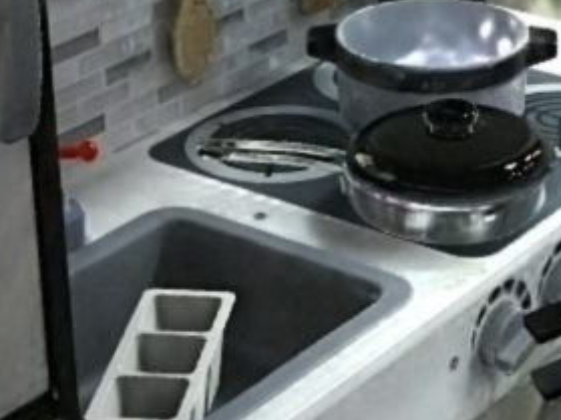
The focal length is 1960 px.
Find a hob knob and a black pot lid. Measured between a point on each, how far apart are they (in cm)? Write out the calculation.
Hob knob: pixel (503, 356), depth ≈ 110.0 cm
Black pot lid: pixel (445, 135), depth ≈ 111.9 cm
Difference in the image plane ≈ 12.8 cm
Depth difference = 111.9 - 110.0 = 1.9 cm
Straight-line distance = sqrt(difference in the image plane^2 + depth difference^2) = sqrt(12.8^2 + 1.9^2) = 12.9 cm
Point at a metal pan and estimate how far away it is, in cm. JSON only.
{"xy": [399, 222], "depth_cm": 109.8}
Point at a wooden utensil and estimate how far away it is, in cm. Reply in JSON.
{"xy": [194, 61], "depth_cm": 125.8}
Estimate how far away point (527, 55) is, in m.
1.235
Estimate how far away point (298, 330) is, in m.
1.093
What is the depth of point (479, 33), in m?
1.303
